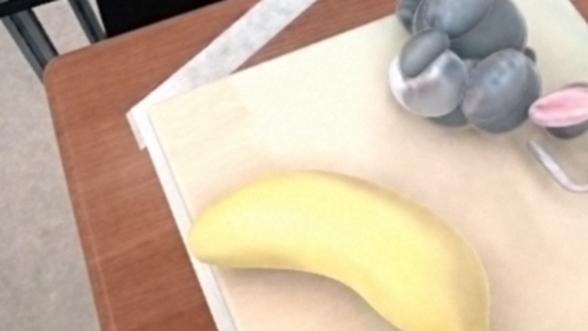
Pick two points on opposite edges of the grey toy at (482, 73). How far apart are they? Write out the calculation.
Real size ≈ 3.9 cm
Edges: (430, 123), (527, 32)
Size in the image = √((527 − 430)² + (123 − 32)²) = 133 px
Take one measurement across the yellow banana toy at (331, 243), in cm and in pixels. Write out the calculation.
Real size ≈ 7.9 cm
Edges: (230, 190), (488, 327)
Size in the image = √((488 − 230)² + (327 − 190)²) = 292 px
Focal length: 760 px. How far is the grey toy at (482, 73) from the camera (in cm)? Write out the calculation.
Depth = focal length × real size ÷ size in the image = 760 × 3.9 ÷ 133 = 22.3 cm
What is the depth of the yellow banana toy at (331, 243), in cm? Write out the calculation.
Depth = focal length × real size ÷ size in the image = 760 × 7.9 ÷ 292 = 20.6 cm
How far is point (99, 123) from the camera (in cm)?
38.8
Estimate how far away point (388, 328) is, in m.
0.215
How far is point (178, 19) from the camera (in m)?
0.417
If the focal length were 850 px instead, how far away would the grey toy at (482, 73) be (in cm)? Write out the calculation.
Depth = focal length × real size ÷ size in the image = 850 × 3.9 ÷ 133 = 24.9 cm
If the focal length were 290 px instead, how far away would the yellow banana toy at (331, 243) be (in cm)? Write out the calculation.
Depth = focal length × real size ÷ size in the image = 290 × 7.9 ÷ 292 = 7.8 cm
